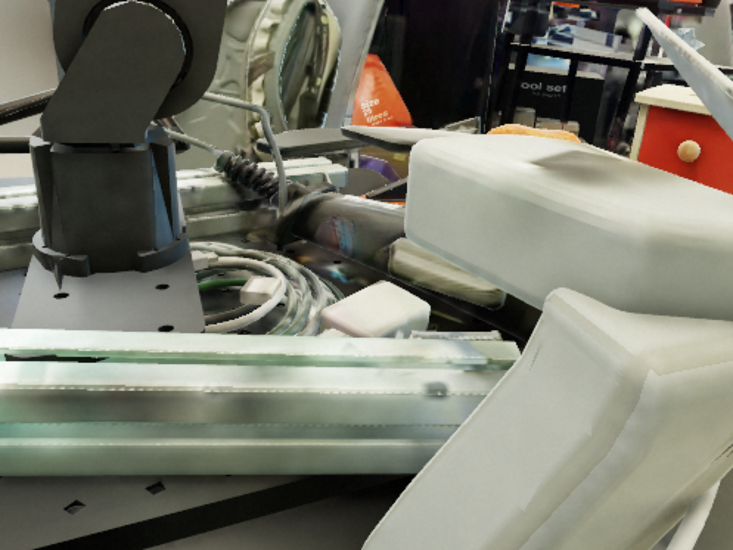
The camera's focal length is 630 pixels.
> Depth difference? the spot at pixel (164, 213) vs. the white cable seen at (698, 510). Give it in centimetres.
18.0 cm
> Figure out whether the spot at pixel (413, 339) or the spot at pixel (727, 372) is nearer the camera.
The spot at pixel (727, 372)
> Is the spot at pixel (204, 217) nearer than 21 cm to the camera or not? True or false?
False
